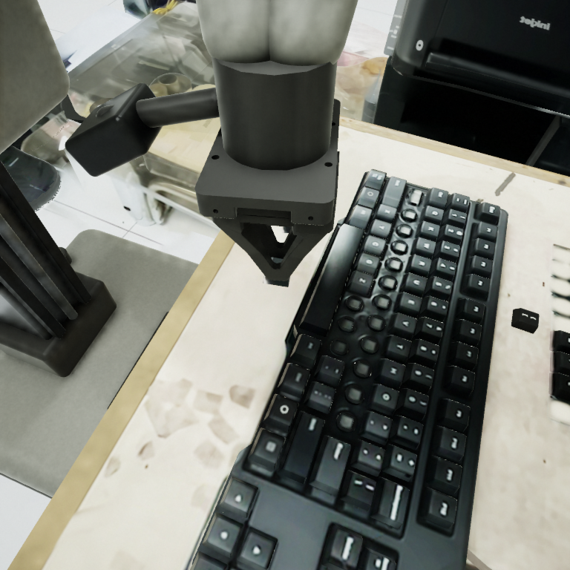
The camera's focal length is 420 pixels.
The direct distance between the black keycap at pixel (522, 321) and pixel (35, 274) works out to 58 centimetres.
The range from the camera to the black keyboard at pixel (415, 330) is 30 centimetres.
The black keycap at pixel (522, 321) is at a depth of 32 centimetres.
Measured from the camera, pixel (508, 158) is 78 centimetres away.
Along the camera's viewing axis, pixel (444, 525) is 23 centimetres out.
